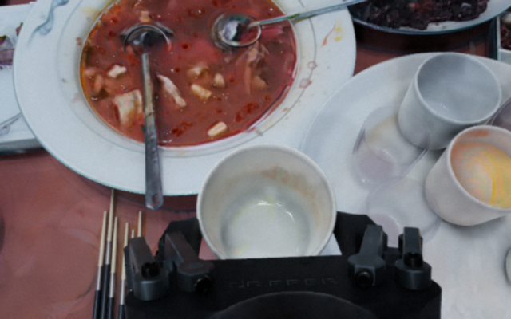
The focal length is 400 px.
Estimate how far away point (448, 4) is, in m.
0.537
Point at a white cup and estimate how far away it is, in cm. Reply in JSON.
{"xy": [286, 189], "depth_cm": 25.7}
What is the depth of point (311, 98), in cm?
42.6
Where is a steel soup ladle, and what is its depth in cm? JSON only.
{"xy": [153, 173], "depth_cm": 38.0}
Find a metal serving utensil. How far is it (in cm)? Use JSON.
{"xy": [305, 12], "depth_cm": 47.6}
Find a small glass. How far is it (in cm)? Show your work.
Location: (387, 132)
Edges: (362, 187), (412, 111)
Size in pixels = √((412 − 362)² + (187 − 111)²) = 91 px
Real size ≈ 8.1 cm
Depth = focal length × real size ÷ size in pixels = 400 × 8.1 ÷ 91 = 35.6 cm
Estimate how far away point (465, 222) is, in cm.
33.9
